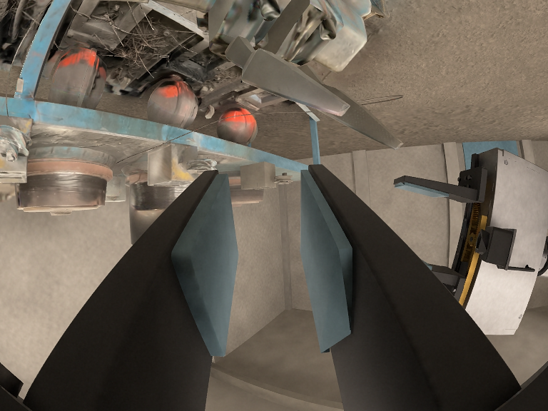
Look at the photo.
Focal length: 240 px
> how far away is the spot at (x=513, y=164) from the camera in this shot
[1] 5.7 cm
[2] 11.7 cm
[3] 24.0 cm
[2]
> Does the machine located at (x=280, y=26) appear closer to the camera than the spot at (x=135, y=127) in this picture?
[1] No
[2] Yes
[2]
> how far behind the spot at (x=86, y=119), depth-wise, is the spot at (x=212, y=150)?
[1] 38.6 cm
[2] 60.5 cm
[2]
